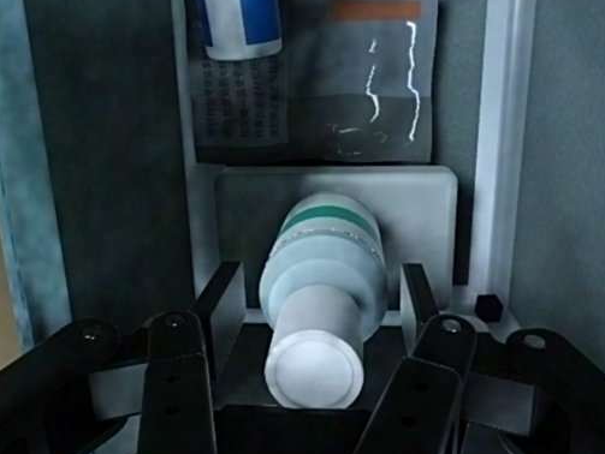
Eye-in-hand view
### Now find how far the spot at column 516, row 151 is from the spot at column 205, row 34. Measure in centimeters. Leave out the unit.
13.9

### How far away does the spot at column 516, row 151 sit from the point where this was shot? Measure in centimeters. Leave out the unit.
19.8

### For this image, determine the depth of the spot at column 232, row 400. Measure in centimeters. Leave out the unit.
18.3

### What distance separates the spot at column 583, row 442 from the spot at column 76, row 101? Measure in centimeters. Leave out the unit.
14.2

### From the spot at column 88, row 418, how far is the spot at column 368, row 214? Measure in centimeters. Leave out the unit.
11.6

